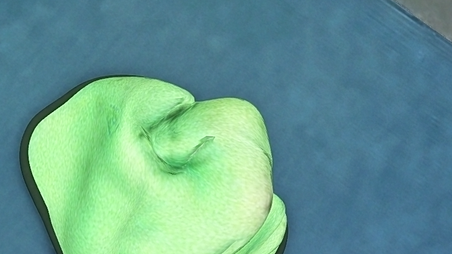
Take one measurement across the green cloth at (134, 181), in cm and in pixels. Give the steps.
True span ≈ 17.5 cm
Endpoints: (24, 181), (272, 181)
Span in the image = 272 - 24 = 248 px
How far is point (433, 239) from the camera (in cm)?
41.3
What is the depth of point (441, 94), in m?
0.45
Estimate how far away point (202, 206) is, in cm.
32.0
